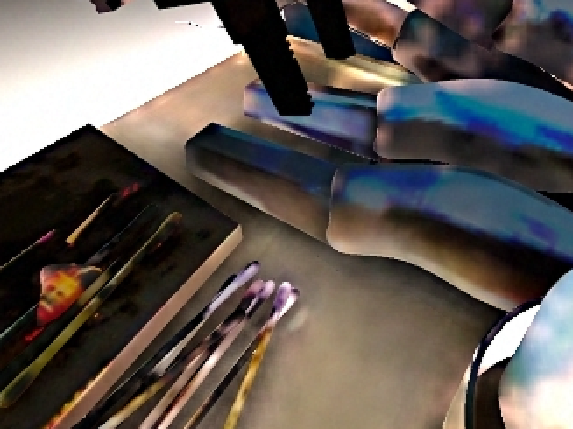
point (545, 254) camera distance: 128 millimeters
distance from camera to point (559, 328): 92 millimeters
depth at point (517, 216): 131 millimeters
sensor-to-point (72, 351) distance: 150 millimeters
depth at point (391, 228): 149 millimeters
